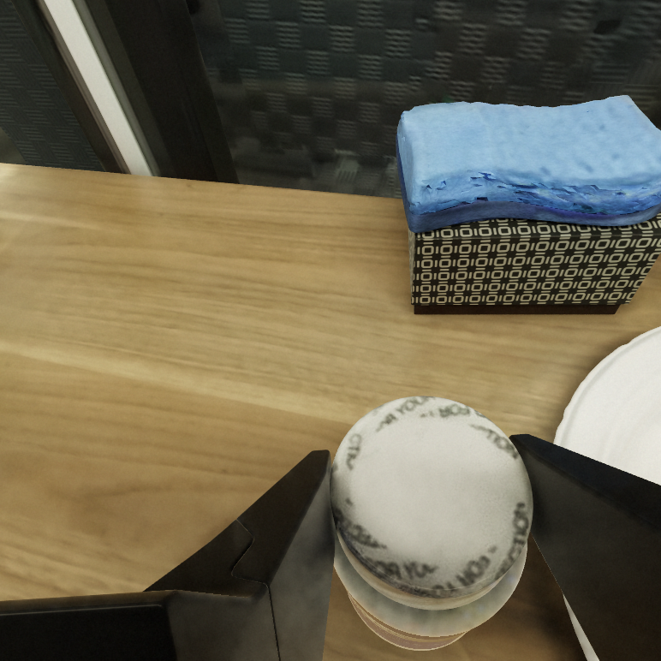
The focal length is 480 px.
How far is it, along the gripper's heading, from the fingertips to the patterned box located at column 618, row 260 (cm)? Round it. 13 cm
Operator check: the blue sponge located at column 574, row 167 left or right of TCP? right
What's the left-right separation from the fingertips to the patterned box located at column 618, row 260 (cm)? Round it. right: 11 cm
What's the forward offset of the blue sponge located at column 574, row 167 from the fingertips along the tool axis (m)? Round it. 0.11 m
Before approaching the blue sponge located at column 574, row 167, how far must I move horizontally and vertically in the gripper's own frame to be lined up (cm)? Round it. right: 8 cm, up: 7 cm
